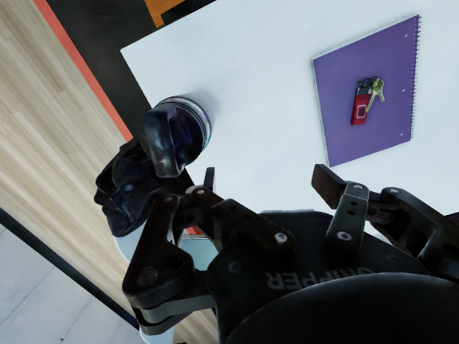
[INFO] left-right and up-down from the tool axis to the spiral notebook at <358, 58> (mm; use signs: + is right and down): [247, -119]
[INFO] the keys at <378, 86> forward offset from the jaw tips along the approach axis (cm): 26.5
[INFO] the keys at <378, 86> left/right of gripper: right
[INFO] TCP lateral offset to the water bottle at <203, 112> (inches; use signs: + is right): -2.4
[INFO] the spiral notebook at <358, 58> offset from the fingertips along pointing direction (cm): 27.3
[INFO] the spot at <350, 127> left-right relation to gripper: right
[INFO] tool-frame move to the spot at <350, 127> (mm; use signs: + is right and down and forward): [273, 24, 272]
